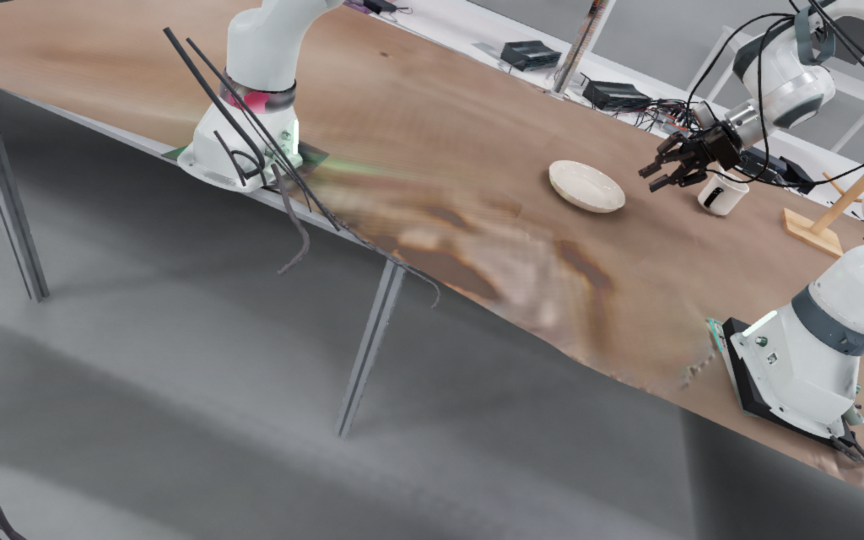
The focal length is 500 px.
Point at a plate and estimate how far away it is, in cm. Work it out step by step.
Location: (590, 191)
Endpoints: (549, 169), (623, 205)
Size in pixels = sqrt((623 - 549)^2 + (205 - 169)^2) = 82 px
True size: about 19.3 cm
Distance from the camera = focal length * true size / size in pixels = 500 * 19.3 / 82 = 117.7 cm
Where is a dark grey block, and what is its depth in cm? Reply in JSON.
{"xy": [515, 51], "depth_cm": 178.0}
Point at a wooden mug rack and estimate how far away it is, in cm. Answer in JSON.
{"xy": [810, 229], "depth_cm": 142.0}
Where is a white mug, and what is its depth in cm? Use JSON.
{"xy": [711, 199], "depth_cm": 129.6}
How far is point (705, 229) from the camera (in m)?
1.265
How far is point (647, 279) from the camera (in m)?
1.014
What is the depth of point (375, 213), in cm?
91.1
